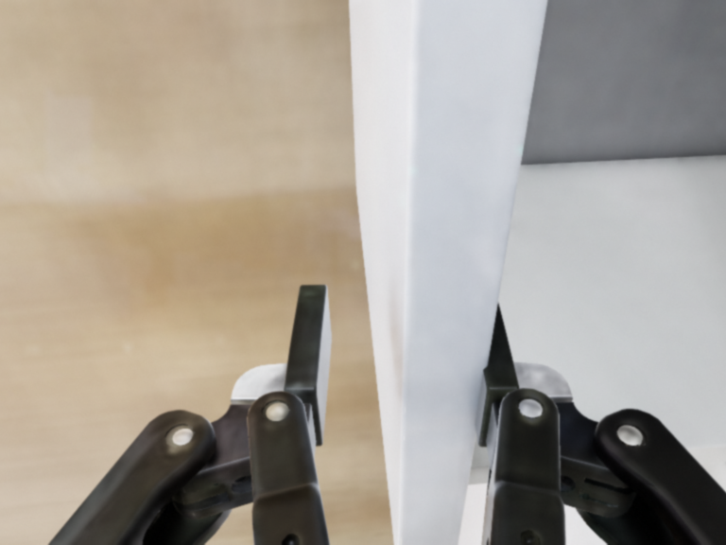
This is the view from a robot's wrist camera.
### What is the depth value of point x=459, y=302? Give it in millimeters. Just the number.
115

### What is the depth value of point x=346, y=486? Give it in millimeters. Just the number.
800

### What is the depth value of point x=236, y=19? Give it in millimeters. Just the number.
410

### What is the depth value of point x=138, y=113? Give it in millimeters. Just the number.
448

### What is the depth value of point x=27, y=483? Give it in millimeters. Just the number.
741

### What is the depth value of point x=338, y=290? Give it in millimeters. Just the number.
573

